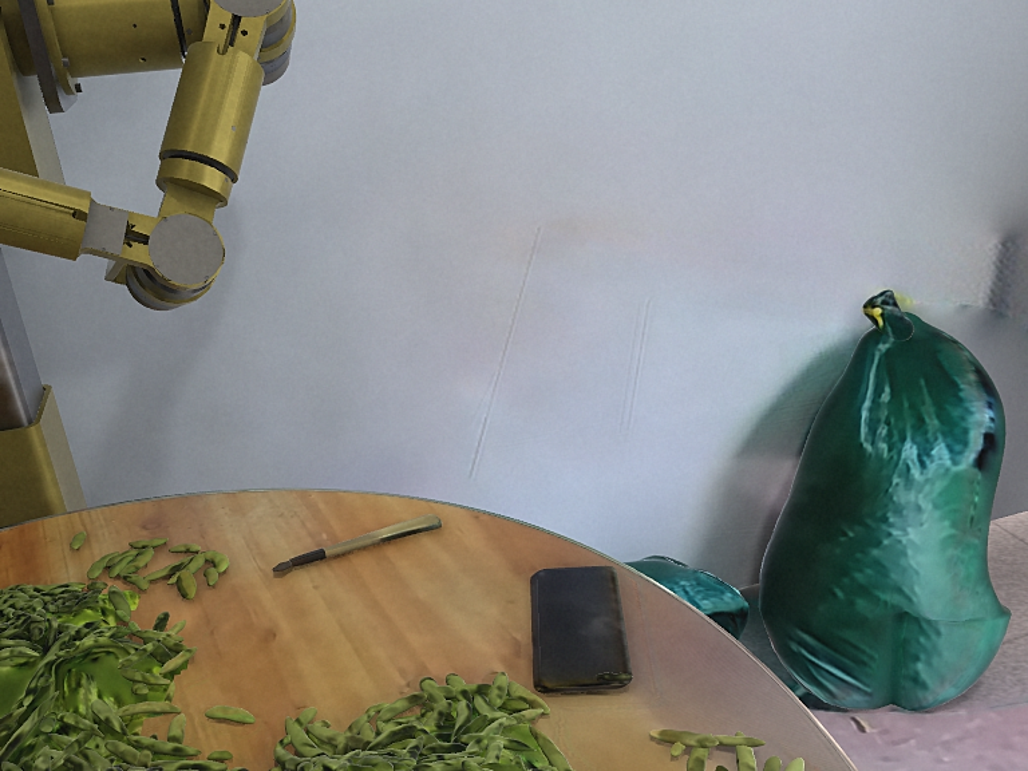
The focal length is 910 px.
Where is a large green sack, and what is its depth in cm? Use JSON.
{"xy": [909, 419], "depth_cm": 169.7}
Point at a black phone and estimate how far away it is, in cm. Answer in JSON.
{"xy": [588, 641], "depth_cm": 78.6}
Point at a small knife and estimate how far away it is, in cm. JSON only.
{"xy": [406, 529], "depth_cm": 96.5}
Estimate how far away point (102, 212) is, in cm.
85.0
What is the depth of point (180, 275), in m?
0.881
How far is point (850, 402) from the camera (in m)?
1.797
